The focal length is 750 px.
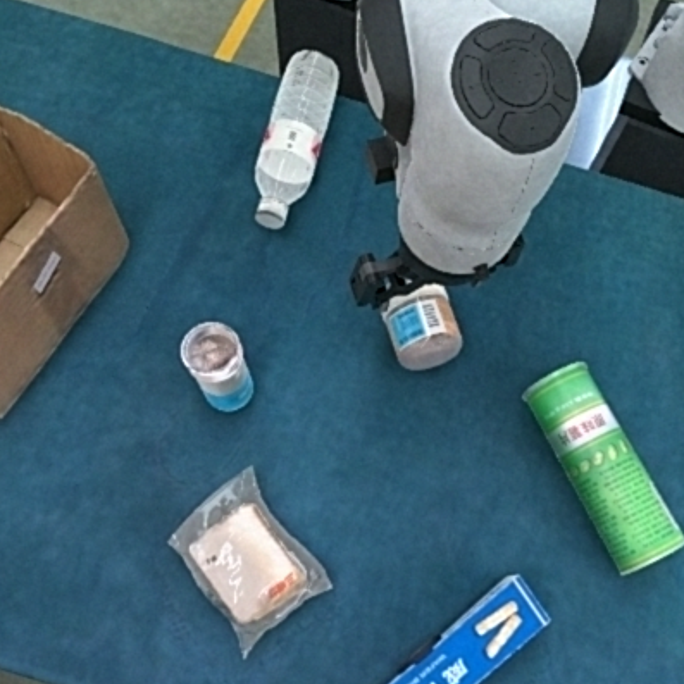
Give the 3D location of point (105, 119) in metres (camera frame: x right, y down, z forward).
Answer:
(-0.273, -0.261, 0.910)

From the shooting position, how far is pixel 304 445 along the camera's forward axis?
76.4 centimetres

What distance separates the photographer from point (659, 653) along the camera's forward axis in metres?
0.691

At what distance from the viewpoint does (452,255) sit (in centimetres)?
50.2

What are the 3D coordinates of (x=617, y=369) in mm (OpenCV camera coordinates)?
(301, 30, 798)

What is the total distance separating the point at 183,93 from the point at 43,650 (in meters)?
0.615

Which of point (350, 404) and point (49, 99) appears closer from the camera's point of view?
point (350, 404)

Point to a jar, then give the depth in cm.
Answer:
(436, 333), 73.6 cm

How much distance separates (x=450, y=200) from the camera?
434mm

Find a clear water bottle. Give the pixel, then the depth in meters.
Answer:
(283, 169), 0.816 meters

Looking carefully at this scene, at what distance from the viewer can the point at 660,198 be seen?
88.3 centimetres

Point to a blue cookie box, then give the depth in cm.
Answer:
(509, 617), 65.8 cm

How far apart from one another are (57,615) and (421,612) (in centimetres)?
32.2

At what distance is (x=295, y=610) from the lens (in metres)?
0.706

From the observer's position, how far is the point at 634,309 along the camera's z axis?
0.826 m

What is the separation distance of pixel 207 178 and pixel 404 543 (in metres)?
0.463

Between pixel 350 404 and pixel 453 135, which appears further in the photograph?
pixel 350 404

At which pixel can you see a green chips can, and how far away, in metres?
[605,460], 0.688 metres

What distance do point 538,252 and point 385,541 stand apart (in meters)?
0.369

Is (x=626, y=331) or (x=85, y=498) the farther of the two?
(x=626, y=331)

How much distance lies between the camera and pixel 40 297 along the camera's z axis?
72.8 cm

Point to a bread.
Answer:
(231, 565)
